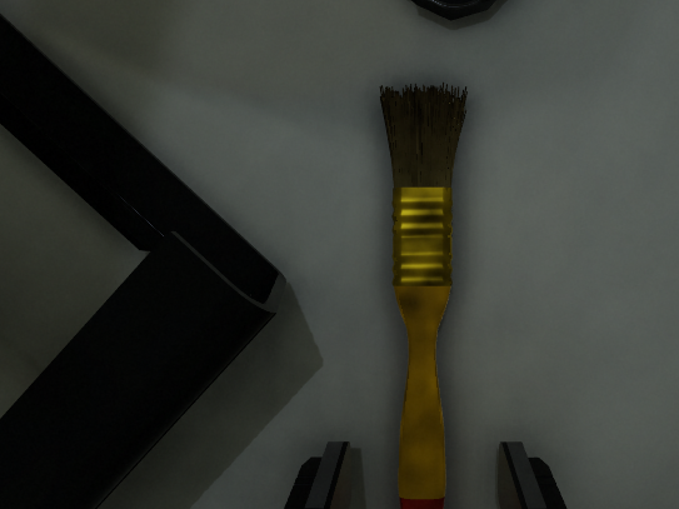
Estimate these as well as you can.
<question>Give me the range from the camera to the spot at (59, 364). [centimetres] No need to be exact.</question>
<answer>~14 cm.</answer>
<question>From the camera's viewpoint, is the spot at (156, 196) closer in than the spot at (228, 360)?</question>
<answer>No.</answer>
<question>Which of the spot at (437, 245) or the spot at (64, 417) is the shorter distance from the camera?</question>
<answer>The spot at (64, 417).</answer>
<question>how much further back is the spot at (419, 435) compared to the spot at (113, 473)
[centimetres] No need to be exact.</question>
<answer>~3 cm.</answer>
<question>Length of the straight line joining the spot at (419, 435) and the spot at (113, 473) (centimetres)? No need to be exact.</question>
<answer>~9 cm.</answer>
